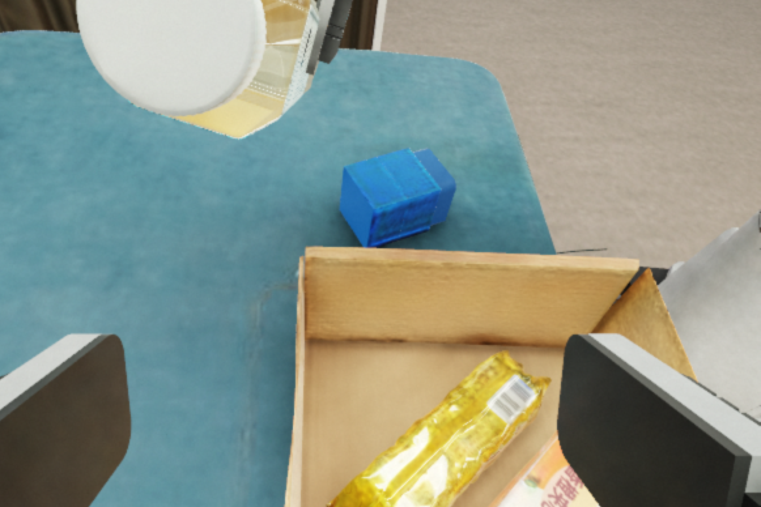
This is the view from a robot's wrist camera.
> Say how far the tool tip is from the blue rectangular block at (403, 192). (Unit: centimetres) Tell me briefly.
About 40.9 cm straight-line.
> Which ways, and how much each, should the gripper shift so its fingertips land on the spot at pixel (255, 434)? (Unit: centimetres) Answer in a sentence.
It's 6.8 cm left, 17.6 cm down and 27.9 cm forward.
> How much more forward travel do the fingers need to be level with the spot at pixel (400, 348)? (Unit: centimetres) Tell me briefly.
Estimated 34.1 cm.
> am i left of the spot at pixel (717, 369)
(Y/N)
Y
> What forward advance puts the fingertips level with the spot at pixel (717, 369)? (Unit: centimetres) Tell me briefly.
Roughly 29.0 cm ahead of the tips.
